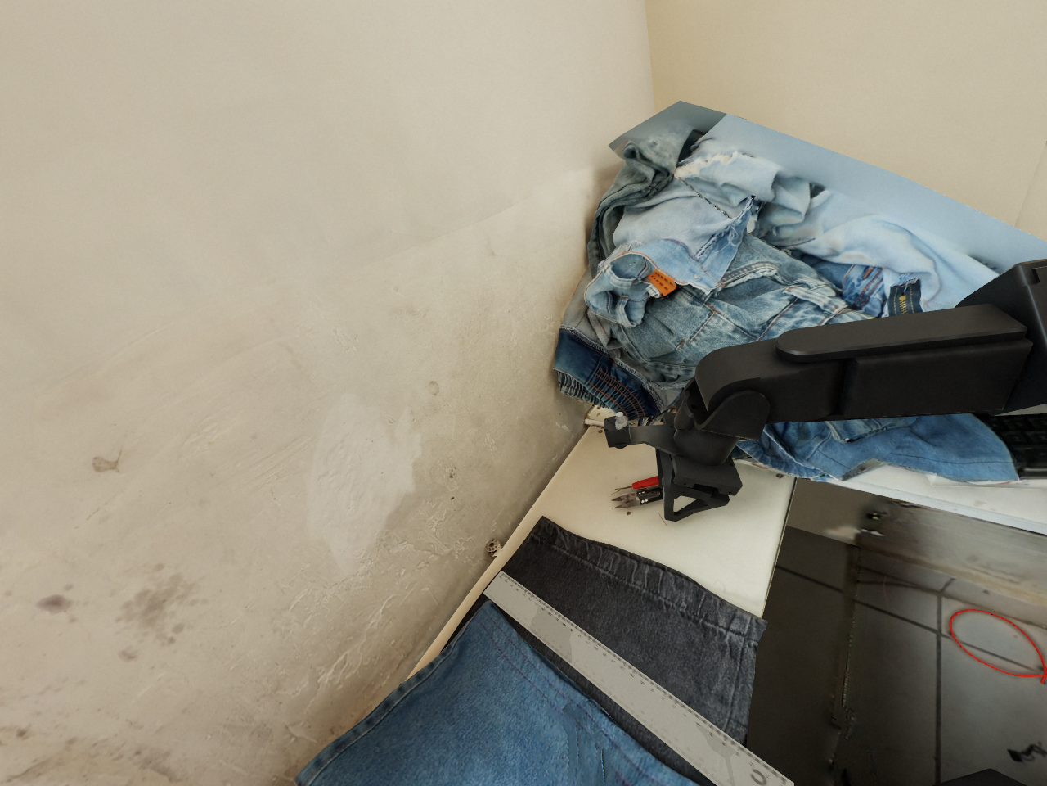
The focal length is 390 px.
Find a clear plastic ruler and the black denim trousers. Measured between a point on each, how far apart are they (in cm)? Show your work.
Clear plastic ruler: at (640, 700), depth: about 34.5 cm
Black denim trousers: at (635, 603), depth: about 41.3 cm
Difference in the image plane: about 5.1 cm
Depth difference = 41.3 - 34.5 = 6.8 cm
Total distance = sqrt(difference in the image plane^2 + depth difference^2) = sqrt(5.1^2 + 6.8^2) = 8.5 cm
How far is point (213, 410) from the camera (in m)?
0.28
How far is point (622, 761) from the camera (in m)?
0.31
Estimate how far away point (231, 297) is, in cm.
27.4
